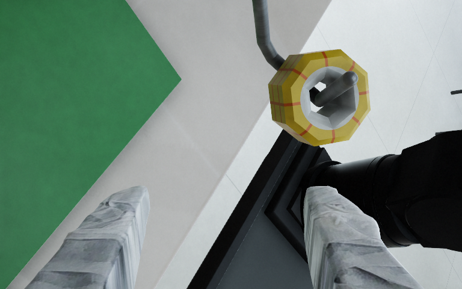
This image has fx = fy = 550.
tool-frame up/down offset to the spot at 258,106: 2.8 inches down
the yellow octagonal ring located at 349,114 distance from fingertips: 2.1 inches
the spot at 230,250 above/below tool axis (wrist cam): 7.8 inches down
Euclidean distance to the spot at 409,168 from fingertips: 13.1 inches
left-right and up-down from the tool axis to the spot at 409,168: 5.7 inches right; 5.3 inches down
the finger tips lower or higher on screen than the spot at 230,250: higher
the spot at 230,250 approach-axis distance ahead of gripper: 9.8 inches
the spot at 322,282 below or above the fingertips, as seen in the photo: below
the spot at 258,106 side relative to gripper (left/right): right
